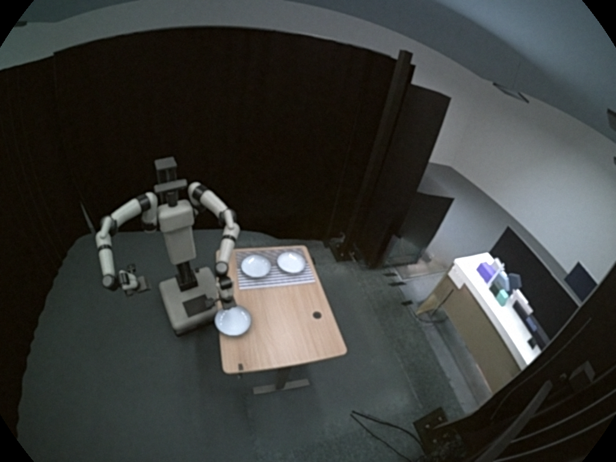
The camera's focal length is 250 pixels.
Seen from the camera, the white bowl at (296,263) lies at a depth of 1.5 m.
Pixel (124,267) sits 1.9 m from the camera.
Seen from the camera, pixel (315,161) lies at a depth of 2.2 m.
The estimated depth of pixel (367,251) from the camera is 2.6 m.
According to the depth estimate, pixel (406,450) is 1.1 m from the camera.
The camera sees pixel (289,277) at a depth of 1.4 m.
